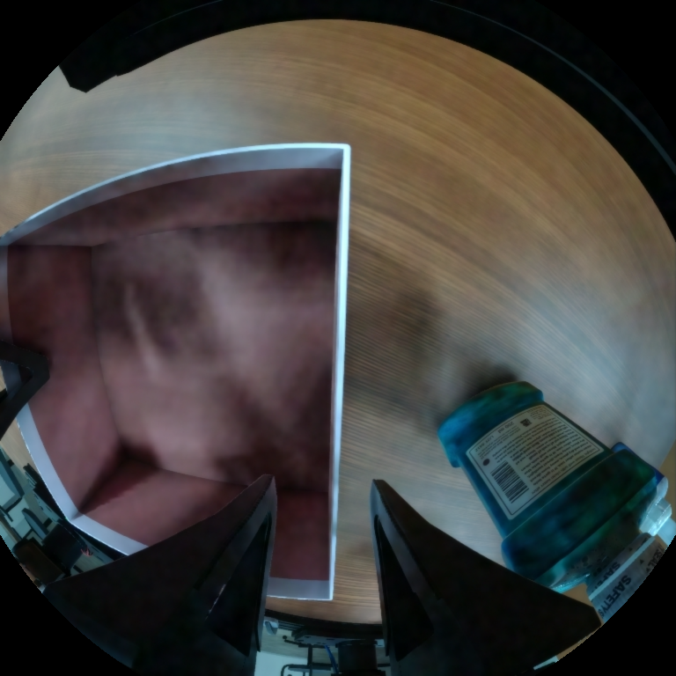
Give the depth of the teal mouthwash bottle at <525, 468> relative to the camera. 92mm.
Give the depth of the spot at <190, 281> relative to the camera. 144mm.
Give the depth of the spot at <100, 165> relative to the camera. 123mm.
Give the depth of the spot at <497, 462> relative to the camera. 108mm.
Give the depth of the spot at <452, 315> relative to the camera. 153mm.
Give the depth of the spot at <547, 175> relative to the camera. 130mm.
